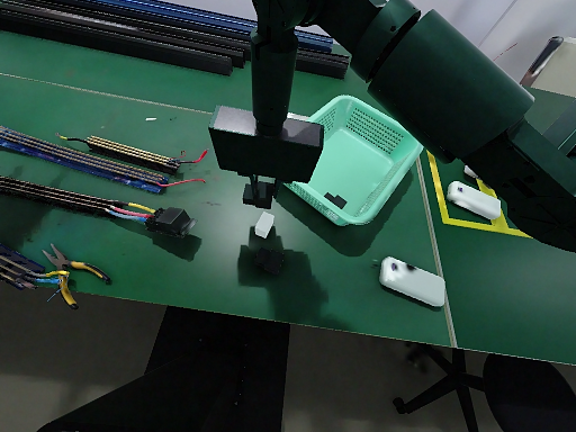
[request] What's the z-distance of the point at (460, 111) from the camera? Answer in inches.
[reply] 5.3 inches
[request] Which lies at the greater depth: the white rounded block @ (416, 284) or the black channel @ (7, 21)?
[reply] the black channel
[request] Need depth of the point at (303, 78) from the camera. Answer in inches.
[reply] 33.6 inches
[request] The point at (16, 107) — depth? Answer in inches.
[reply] 24.4 inches
